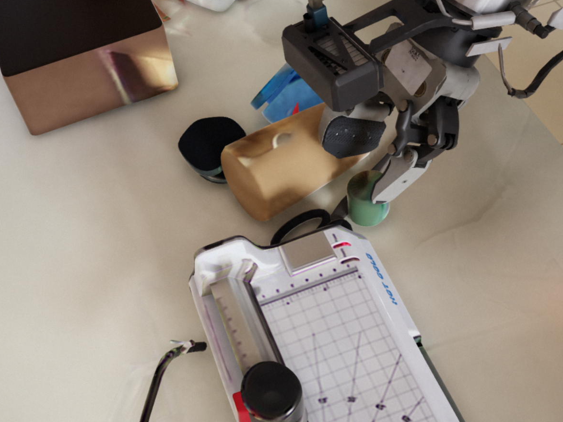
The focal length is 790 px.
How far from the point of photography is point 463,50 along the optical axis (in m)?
0.529

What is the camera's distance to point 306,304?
529 mm

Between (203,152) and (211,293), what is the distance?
0.586 feet

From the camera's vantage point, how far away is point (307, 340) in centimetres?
51.1

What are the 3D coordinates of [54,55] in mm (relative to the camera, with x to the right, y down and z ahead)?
(-206, -141, 715)

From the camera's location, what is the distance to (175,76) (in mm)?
775

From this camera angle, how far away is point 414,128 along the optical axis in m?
0.553

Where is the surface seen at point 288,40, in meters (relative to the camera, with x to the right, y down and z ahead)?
(0.004, -0.107, 0.495)

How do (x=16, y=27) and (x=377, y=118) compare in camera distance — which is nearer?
(x=377, y=118)

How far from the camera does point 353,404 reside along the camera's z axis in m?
0.478

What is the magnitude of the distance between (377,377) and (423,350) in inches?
2.36

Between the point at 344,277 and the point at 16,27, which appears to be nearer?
the point at 344,277

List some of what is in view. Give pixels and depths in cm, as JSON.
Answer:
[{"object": "black cord", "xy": [160, 370], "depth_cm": 53.8}, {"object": "tin box", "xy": [123, 51], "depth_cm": 72.8}]

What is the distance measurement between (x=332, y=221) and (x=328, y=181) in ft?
0.119

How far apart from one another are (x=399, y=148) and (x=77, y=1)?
1.267ft

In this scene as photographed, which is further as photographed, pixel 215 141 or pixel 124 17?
pixel 124 17

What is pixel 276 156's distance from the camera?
2.040 ft

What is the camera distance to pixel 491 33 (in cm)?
52.5
